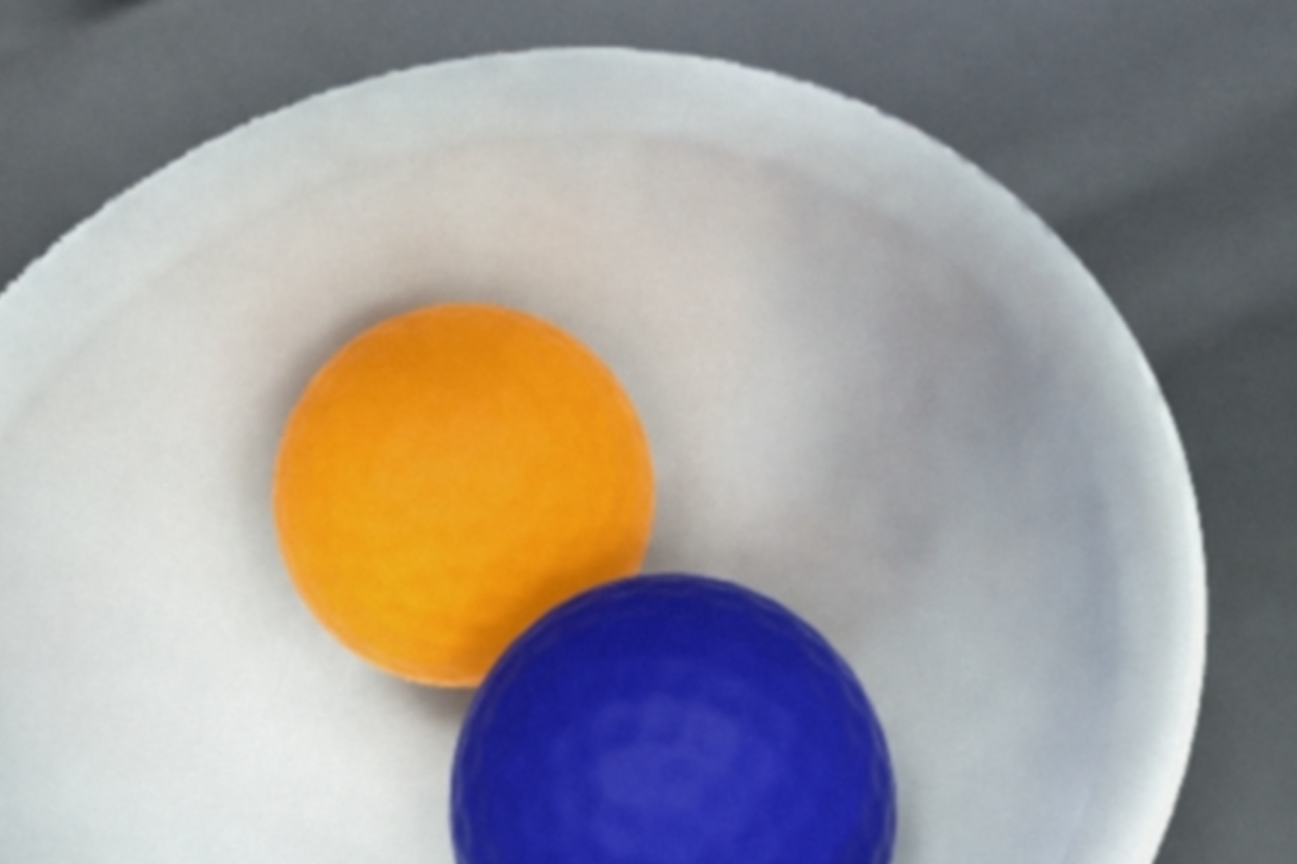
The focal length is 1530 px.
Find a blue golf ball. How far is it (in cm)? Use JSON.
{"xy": [714, 718], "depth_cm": 11.9}
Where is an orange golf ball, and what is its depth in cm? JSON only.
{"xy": [381, 470], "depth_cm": 13.9}
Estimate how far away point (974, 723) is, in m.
0.14
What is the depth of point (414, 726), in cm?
16.5
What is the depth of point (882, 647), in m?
0.16
